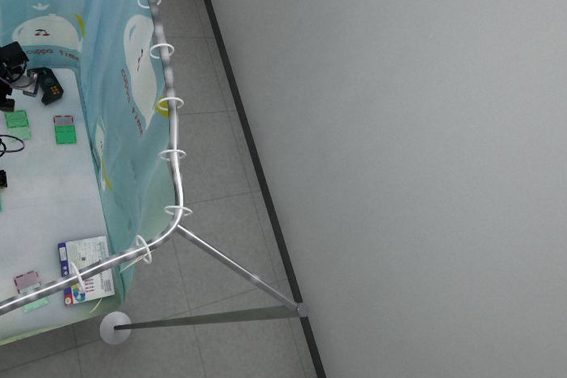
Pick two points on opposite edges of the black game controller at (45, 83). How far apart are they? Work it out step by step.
Actual span: about 15.0 cm
Endpoints: (37, 68), (55, 100)
Span in pixels = sqrt((55 - 37)^2 + (100 - 68)^2) = 37 px
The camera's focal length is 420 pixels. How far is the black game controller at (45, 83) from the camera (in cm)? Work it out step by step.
Depth = focal length * actual span / span in pixels = 420 * 15.0 / 37 = 170.3 cm
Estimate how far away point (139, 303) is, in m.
2.244
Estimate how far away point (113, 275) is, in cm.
154.0
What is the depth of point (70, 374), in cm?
200.0
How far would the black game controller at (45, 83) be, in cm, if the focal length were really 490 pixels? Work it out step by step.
Depth = focal length * actual span / span in pixels = 490 * 15.0 / 37 = 198.6 cm
